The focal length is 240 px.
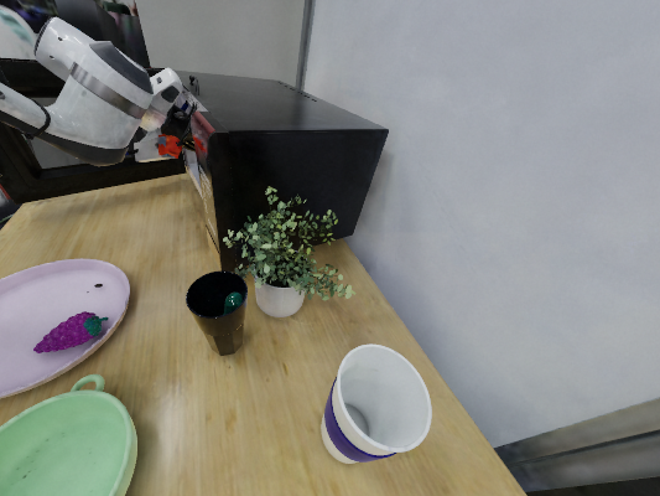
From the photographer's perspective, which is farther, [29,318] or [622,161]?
[29,318]

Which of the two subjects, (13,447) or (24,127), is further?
(24,127)

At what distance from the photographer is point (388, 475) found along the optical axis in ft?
1.01

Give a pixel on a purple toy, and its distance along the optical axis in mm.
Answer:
(68,329), 306 mm

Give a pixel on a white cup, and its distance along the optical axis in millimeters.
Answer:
(359, 413), 348 millimeters

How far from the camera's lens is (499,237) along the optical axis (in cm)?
37.3

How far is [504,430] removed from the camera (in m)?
0.41

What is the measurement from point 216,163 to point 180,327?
0.923 feet

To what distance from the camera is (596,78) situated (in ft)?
0.91

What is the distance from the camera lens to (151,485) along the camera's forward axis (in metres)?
0.25

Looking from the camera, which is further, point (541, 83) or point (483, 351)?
point (483, 351)

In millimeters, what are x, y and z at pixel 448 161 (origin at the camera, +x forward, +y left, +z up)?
(421, -190, 143)

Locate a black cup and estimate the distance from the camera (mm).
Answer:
[207,314], 346 mm

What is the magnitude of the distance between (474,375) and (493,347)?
6.9cm

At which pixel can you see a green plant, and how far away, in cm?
(277, 288), 37.6 cm

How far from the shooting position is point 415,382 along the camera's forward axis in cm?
25.1

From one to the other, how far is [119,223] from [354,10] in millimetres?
753

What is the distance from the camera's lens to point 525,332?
1.188 ft

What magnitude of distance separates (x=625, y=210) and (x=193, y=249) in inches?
25.93

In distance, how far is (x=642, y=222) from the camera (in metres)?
0.27

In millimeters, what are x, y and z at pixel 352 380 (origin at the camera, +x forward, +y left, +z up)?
(306, -23, -166)
